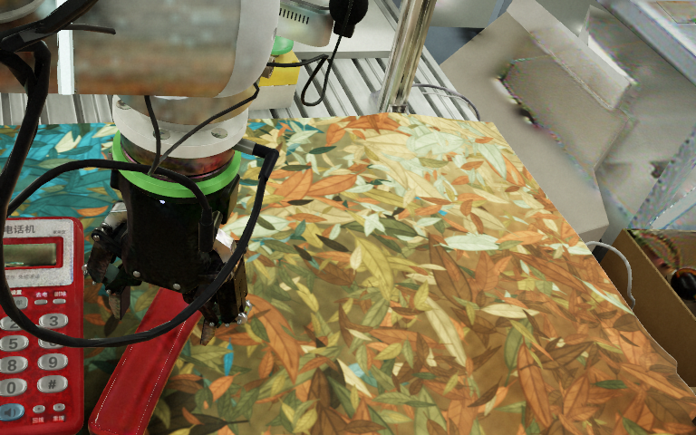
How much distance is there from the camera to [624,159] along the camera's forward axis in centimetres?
210.0

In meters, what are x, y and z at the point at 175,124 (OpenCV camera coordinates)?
(-0.108, -0.058, 0.476)

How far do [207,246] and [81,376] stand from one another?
19.2 centimetres

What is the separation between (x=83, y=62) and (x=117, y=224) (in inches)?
12.38

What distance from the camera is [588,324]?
0.832 m

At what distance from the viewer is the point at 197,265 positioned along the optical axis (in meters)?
0.571

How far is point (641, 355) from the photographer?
0.811 m

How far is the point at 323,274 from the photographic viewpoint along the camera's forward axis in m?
0.807

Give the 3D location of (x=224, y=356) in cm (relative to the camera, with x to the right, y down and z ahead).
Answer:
(-11.5, 12.9, 70.6)

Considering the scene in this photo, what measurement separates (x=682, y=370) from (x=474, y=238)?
89.1 centimetres

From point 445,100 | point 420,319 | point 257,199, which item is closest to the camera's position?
point 257,199

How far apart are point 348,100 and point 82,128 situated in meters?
0.356

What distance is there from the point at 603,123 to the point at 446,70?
43.2 centimetres

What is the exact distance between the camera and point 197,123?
0.459m

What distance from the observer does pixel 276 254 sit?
0.813 metres

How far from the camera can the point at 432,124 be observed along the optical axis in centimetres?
103.6

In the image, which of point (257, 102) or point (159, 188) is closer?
point (159, 188)

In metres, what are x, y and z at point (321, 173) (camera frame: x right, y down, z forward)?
(-0.033, -0.054, 0.926)

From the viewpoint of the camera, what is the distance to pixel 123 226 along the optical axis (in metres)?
0.591

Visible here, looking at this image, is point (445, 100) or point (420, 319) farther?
point (445, 100)

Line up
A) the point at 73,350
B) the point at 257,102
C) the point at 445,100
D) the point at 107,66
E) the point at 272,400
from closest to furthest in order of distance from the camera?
the point at 107,66, the point at 73,350, the point at 272,400, the point at 257,102, the point at 445,100

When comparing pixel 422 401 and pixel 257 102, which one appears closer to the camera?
pixel 422 401

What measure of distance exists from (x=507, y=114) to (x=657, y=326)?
2.065 feet
